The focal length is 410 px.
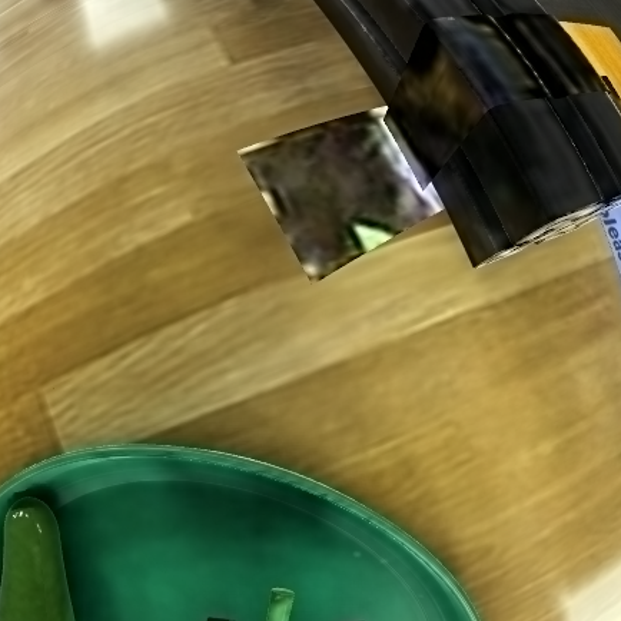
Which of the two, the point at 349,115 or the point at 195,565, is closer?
the point at 195,565

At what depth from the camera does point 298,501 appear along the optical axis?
101 mm

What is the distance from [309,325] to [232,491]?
0.051 metres

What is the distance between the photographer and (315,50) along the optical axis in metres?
0.127

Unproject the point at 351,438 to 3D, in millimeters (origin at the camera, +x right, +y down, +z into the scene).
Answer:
(11, 35, 109)

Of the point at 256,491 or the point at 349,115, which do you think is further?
the point at 349,115

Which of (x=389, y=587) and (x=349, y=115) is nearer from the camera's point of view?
(x=389, y=587)

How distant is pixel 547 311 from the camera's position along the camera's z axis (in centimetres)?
11.5

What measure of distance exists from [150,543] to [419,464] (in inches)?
3.24

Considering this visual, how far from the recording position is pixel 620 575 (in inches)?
4.03

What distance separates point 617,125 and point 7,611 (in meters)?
0.210

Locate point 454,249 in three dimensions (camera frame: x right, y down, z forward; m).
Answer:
(0.043, -0.019, 0.117)

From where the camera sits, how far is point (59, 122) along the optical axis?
0.122 m

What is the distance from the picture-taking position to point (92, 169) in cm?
11.9

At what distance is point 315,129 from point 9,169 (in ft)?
0.370

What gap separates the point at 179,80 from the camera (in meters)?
0.125

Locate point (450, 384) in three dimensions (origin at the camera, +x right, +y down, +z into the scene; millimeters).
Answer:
(40, 20, 112)

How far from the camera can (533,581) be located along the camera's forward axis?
0.103 m

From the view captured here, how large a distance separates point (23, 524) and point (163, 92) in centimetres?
14.3

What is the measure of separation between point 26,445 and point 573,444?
0.179 m

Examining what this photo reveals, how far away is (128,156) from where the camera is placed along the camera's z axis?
4.72 inches
